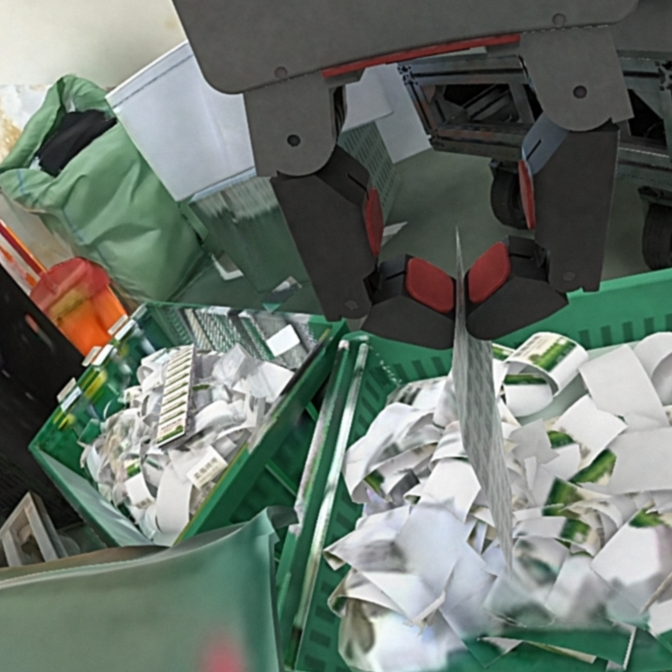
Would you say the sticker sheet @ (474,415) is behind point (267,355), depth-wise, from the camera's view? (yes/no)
no
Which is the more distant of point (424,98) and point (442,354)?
Point (424,98) is more distant.
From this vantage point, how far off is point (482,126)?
Its depth is about 30.0 in.
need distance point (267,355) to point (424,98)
About 20.0 in apart.
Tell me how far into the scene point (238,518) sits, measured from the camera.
Its depth is about 22.1 in.
